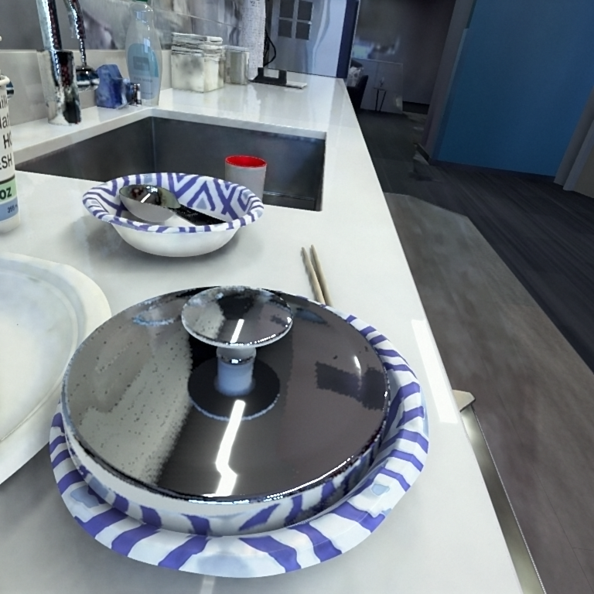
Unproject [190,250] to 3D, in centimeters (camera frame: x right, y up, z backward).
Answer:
(-8.7, 3.8, -34.4)

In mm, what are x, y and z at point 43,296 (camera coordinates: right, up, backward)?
(-155, 0, -258)

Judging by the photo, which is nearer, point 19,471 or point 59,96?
point 19,471

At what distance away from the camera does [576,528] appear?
113.2 centimetres

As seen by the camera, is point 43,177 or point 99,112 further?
point 99,112

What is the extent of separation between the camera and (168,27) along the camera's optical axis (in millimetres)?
1306

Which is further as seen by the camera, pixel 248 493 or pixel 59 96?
pixel 59 96

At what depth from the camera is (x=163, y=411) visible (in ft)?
0.467

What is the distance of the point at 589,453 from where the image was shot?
136.8 cm

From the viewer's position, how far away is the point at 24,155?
22.98 inches

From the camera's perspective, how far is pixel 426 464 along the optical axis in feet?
0.660

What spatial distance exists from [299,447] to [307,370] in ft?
0.121

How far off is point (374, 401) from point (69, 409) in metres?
0.108

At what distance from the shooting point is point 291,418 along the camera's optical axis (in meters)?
0.146

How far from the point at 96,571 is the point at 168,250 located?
23.6cm

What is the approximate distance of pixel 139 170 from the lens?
0.974m

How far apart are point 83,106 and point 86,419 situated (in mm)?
925

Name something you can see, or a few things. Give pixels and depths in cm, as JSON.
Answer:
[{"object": "shiny lid", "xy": [225, 369], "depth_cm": 16.3}, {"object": "metal scoop", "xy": [133, 196], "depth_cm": 39.7}, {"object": "container", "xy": [186, 72], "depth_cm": 131.0}, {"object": "dish soap bottle", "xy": [137, 49], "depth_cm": 94.0}]
